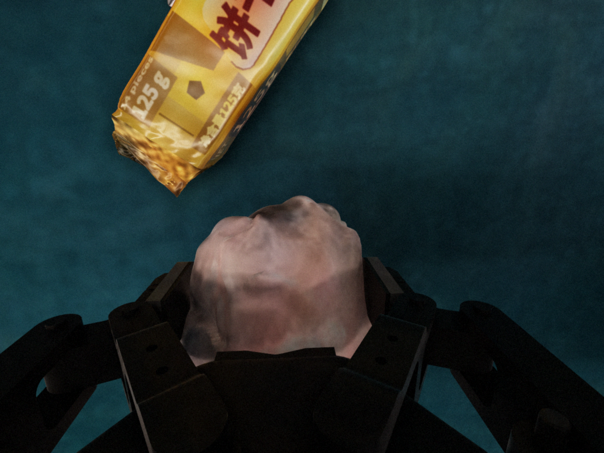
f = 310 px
**Question:** how much deeper in the frame is pixel (573, 356) than pixel (292, 76)
(in cm) A rough figure will do. Use a full sentence.
**Answer:** Relative to the camera, pixel (573, 356) is deeper than pixel (292, 76) by 8 cm.

**Question:** Tell me the distance between the camera and the yellow snack packet at pixel (202, 113). (in cm) A rough figure will do. Use a full sentence.
**Answer:** Relative to the camera, the yellow snack packet at pixel (202, 113) sits at a depth of 17 cm.

**Question:** Answer this for the image: pixel (440, 37) closer to the camera than pixel (440, 423)?
**Answer:** no

**Question:** Estimate how far the yellow snack packet at pixel (202, 113) lies from pixel (292, 76) in the physical scene. (in cm) A rough figure will do. Use a full sentence.
**Answer:** The distance separating pixel (292, 76) and the yellow snack packet at pixel (202, 113) is roughly 7 cm.

